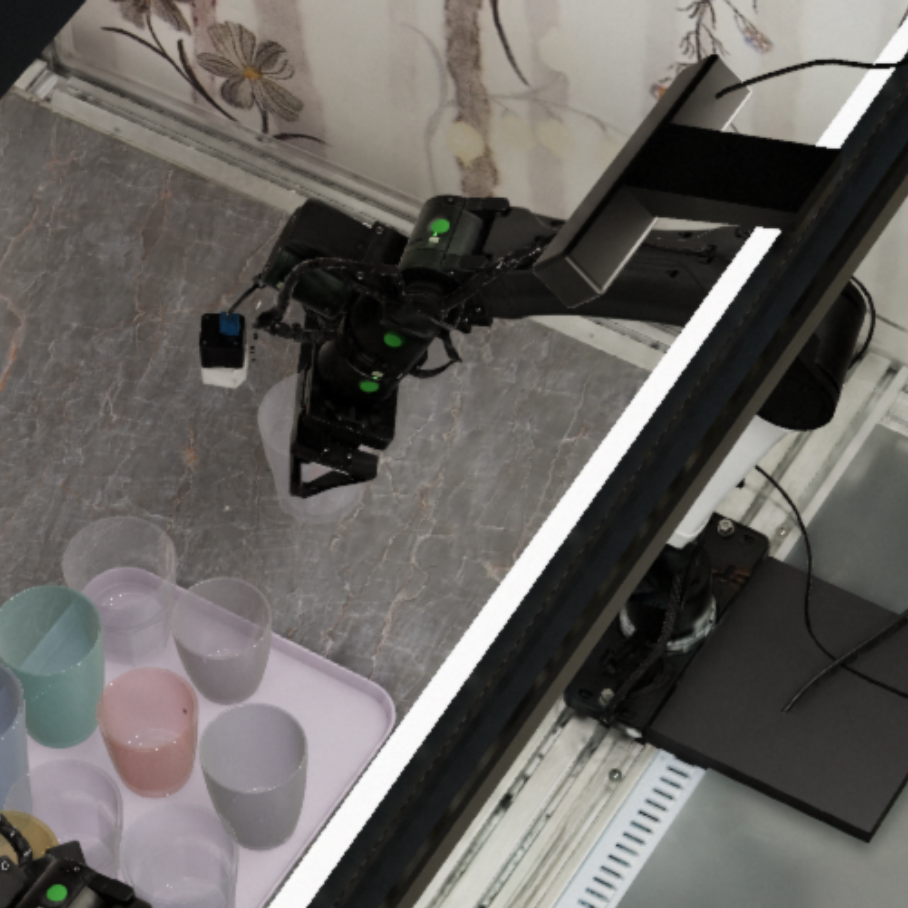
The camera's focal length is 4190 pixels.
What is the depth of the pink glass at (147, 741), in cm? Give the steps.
Physical span ≈ 9.7 cm
Endpoints: (147, 666), (147, 796)
Span in the image = 796 − 666 = 130 px
Distance = focal length × physical span ÷ span in the image = 4190 × 9.7 ÷ 130 = 312.6 cm
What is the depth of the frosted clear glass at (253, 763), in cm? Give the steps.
Physical span ≈ 11.0 cm
Endpoints: (253, 703), (253, 850)
Span in the image = 850 − 703 = 147 px
Distance = focal length × physical span ÷ span in the image = 4190 × 11.0 ÷ 147 = 313.5 cm
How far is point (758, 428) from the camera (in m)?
2.862
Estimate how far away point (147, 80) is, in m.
3.544
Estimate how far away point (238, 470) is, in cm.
325.1
